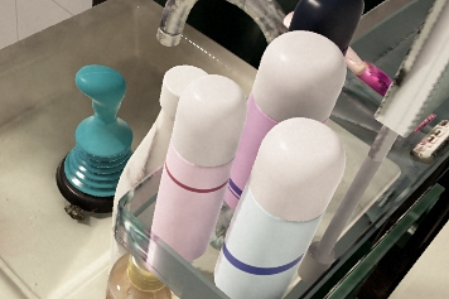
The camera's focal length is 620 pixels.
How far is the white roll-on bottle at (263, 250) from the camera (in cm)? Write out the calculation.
Actual size ≈ 2.9 cm
Opposite edges: (225, 234), (298, 266)
Size in the image = √((298 - 225)² + (266 - 234)²) = 80 px
Distance = focal length × actual size / size in the image = 620 × 2.9 / 80 = 22.5 cm
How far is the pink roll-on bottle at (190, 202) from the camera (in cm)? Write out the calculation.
Actual size ≈ 2.5 cm
Opposite edges: (157, 194), (220, 210)
Size in the image = √((220 - 157)² + (210 - 194)²) = 65 px
Distance = focal length × actual size / size in the image = 620 × 2.5 / 65 = 23.8 cm
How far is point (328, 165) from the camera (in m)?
0.19
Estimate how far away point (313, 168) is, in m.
0.19
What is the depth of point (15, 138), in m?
0.68
